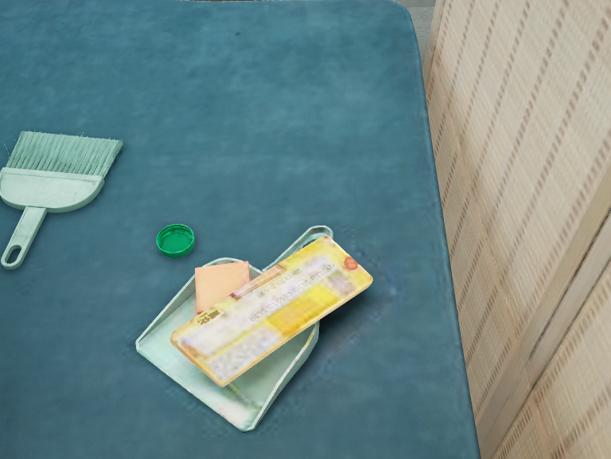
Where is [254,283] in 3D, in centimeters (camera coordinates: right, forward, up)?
(-4.5, 59.9, -4.8)

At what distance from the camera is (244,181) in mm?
762

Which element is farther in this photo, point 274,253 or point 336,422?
point 274,253

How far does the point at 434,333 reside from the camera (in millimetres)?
635

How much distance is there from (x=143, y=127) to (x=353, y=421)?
17.52 inches

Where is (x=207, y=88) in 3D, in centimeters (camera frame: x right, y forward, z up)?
(-12.6, 86.7, 18.0)

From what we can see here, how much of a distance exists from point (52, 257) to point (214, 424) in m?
0.26

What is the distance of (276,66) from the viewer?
0.90 meters

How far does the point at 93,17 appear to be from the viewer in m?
0.97

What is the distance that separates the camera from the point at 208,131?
815mm

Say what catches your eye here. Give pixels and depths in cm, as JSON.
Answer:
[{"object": "yellow box", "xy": [327, 271], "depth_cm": 62.4}, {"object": "green hand broom", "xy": [60, 170], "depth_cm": 76.2}, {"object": "green cap", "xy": [177, 239], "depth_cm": 70.8}]

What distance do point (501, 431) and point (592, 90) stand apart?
47.5cm

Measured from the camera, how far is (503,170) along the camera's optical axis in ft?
2.50

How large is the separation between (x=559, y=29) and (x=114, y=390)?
0.51m

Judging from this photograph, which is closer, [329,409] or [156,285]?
[329,409]

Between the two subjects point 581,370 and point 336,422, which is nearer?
point 336,422

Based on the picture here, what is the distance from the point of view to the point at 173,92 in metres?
0.86

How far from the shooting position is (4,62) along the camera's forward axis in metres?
0.91
